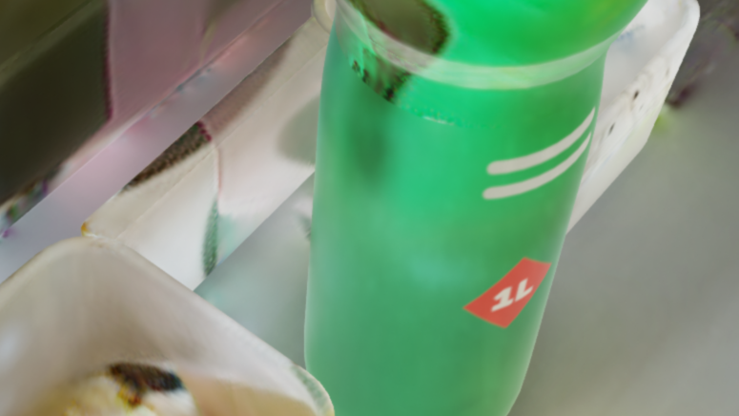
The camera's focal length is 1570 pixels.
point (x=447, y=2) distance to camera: 0.290 m.
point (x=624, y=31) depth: 0.510 m.
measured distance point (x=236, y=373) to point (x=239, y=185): 0.073 m.
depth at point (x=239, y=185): 0.463 m.
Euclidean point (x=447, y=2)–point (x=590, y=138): 0.079 m.
